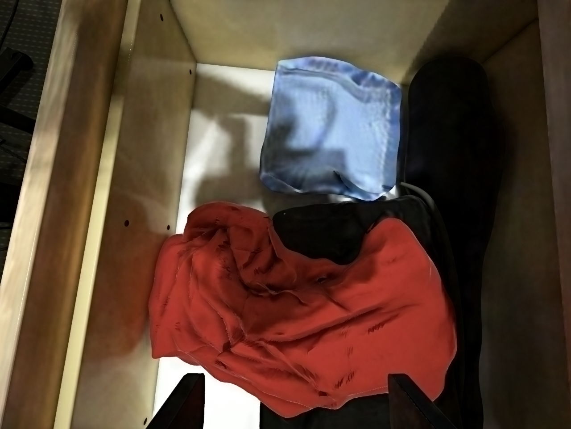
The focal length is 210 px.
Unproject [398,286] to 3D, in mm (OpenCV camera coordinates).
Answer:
(111, 71, 203)

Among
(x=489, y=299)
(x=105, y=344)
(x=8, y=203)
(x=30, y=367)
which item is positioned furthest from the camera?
(x=8, y=203)

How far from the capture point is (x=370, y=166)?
0.308 metres

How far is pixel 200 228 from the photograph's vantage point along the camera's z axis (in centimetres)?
27.5

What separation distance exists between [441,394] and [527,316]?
0.459ft

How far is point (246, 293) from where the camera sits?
0.216 metres

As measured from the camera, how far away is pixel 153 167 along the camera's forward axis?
0.821 ft

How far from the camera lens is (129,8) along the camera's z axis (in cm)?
20.6

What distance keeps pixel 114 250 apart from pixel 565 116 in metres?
0.396

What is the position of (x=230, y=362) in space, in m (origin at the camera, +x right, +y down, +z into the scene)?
(-0.053, 0.143, 0.199)

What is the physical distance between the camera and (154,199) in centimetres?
25.7

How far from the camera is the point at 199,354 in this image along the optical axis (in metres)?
0.230

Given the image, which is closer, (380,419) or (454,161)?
(380,419)

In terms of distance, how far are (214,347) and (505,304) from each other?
0.361 m

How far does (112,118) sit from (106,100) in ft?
0.055

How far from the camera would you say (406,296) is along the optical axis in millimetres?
208

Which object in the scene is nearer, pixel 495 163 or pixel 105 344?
pixel 105 344

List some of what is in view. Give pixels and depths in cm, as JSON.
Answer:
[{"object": "red cloth", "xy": [247, 325], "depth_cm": 19.8}, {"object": "light blue folded cloth", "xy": [346, 137], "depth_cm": 30.2}]
